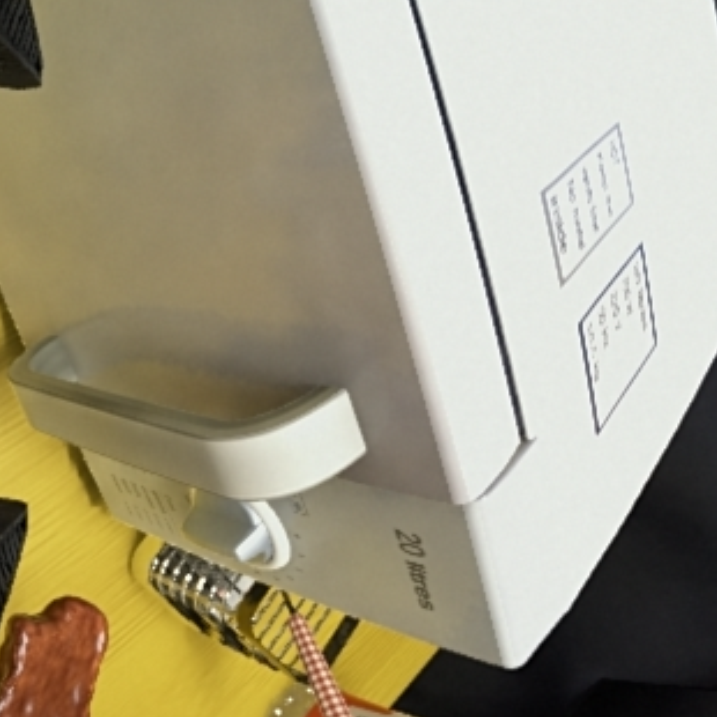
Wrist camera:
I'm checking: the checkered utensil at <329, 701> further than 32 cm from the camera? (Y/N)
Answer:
Y
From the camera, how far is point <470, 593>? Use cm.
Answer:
25.6 cm.
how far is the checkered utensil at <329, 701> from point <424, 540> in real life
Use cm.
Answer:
18.7 cm or so.
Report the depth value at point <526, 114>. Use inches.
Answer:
Maybe 9.2 in.
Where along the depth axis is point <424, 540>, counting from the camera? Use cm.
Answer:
Roughly 25.6 cm.
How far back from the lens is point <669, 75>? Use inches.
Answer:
About 12.8 in.
